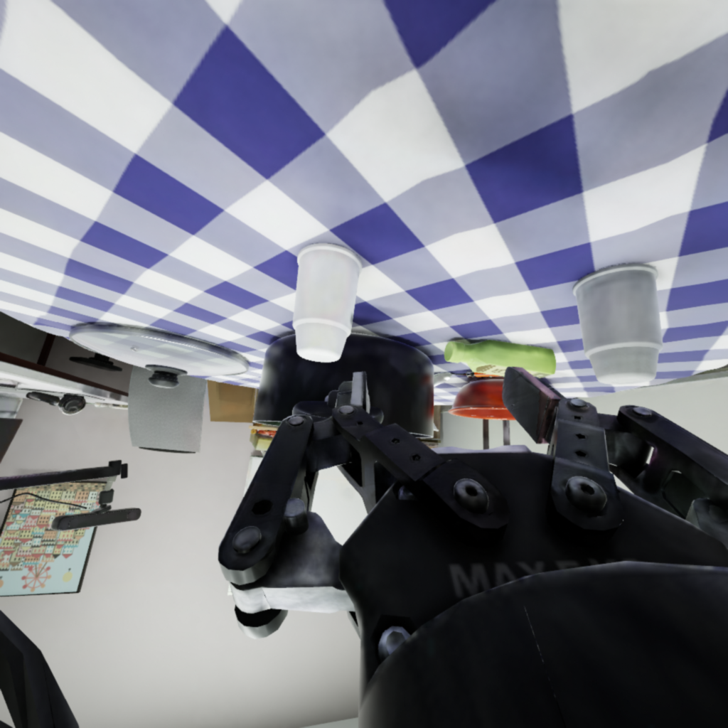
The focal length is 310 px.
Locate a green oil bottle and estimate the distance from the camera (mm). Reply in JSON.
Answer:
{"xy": [456, 352], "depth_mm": 334}

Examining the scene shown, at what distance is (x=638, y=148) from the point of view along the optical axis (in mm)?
122

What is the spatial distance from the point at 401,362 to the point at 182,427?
5.359ft

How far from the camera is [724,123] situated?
11.1 centimetres

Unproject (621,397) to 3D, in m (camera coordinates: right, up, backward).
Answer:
(1.007, -0.132, -1.199)

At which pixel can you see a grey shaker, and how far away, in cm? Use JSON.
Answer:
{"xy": [622, 357], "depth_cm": 18.5}

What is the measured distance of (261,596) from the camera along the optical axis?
0.07 m

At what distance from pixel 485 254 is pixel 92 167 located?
0.720ft

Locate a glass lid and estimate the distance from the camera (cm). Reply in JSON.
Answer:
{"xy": [155, 358], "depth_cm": 44.9}

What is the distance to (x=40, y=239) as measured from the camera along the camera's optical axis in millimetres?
220

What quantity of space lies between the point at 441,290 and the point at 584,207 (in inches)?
4.11

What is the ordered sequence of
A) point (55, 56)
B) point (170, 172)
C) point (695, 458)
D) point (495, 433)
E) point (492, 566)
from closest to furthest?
point (492, 566), point (695, 458), point (55, 56), point (170, 172), point (495, 433)

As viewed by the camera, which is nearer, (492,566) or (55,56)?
(492,566)

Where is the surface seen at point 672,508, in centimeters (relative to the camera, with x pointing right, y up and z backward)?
(9.5, -4.4, -9.4)

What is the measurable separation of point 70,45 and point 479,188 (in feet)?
0.53

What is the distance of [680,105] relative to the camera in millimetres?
106

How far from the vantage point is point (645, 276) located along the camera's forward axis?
0.19 metres

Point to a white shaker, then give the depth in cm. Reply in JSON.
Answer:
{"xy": [335, 278], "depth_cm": 19.4}

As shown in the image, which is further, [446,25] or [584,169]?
[584,169]

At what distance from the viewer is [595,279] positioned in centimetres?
20.1

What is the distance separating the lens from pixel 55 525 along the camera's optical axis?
0.67m
